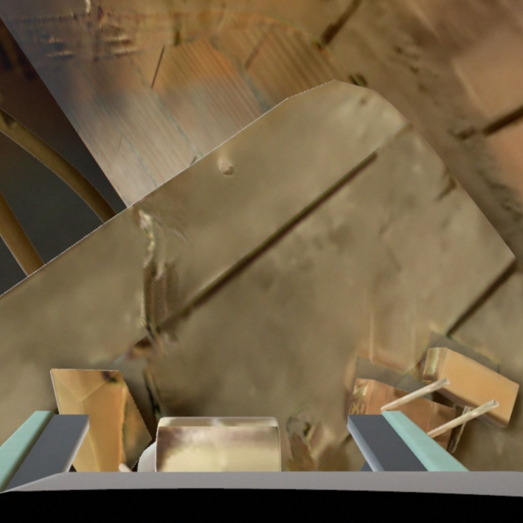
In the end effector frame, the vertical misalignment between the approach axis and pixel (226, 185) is 6 centimetres up.
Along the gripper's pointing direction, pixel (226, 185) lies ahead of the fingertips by 16 centimetres.
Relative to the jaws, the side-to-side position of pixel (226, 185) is 1 centimetre to the right.
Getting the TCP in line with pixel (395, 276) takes 10 centimetres to the right and 1 centimetre up.
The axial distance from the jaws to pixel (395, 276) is 17 centimetres.
